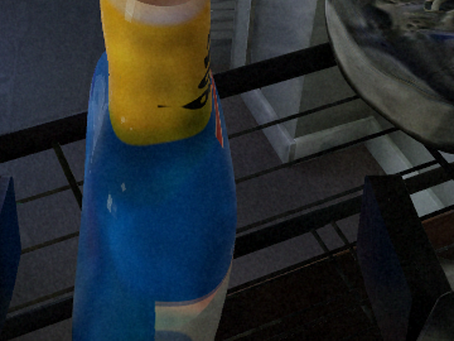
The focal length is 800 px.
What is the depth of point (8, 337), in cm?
54.3
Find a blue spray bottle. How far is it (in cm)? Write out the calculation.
Pixel: (150, 282)
Opposite edges: (86, 152), (231, 163)
Size in pixels = √((231 - 86)² + (163 - 152)²) = 145 px
True size ≈ 5.0 cm
Depth = focal length × true size / size in pixels = 800 × 5.0 / 145 = 27.6 cm
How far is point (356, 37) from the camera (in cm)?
45.4
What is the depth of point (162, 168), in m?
0.252
